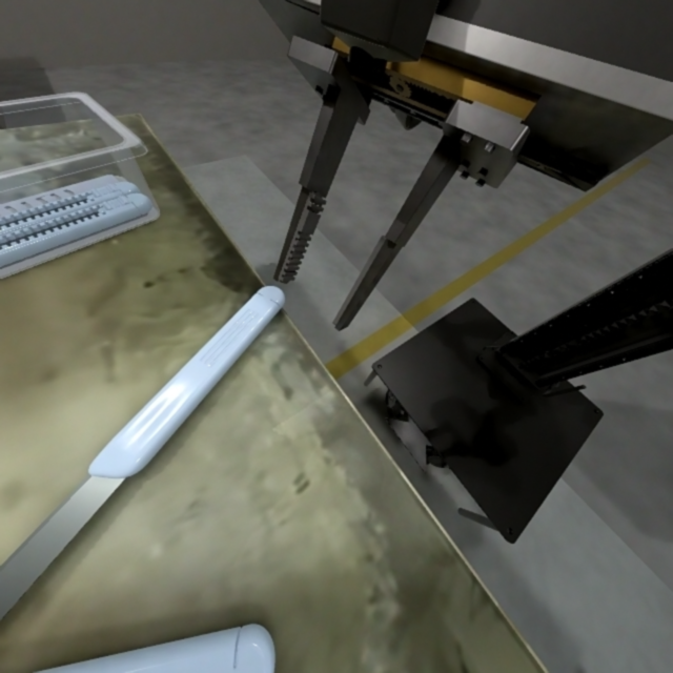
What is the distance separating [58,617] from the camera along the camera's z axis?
0.322 feet

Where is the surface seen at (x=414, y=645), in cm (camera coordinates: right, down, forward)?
(3.8, 14.8, 10.4)

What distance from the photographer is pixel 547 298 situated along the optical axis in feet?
4.283

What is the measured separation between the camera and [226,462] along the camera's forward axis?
132 millimetres

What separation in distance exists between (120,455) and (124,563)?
5.0cm

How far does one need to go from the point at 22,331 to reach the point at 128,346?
7.5 centimetres

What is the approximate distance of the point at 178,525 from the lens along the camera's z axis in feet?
0.382

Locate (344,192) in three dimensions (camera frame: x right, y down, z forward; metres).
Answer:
(0.059, -1.070, 1.625)

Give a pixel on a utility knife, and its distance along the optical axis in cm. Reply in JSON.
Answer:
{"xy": [159, 422], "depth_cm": 12.6}

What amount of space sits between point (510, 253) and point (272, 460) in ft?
6.277

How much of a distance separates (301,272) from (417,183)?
118.5 cm

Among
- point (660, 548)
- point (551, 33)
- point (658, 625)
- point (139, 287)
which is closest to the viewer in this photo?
point (551, 33)

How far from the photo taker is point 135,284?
0.185 meters

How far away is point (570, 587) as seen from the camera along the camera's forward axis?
697 millimetres

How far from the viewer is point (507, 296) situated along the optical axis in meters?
1.282

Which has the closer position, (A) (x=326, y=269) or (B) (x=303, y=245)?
(B) (x=303, y=245)

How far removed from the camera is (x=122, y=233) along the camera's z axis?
21.0 cm

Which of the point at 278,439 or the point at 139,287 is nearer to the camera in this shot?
the point at 278,439
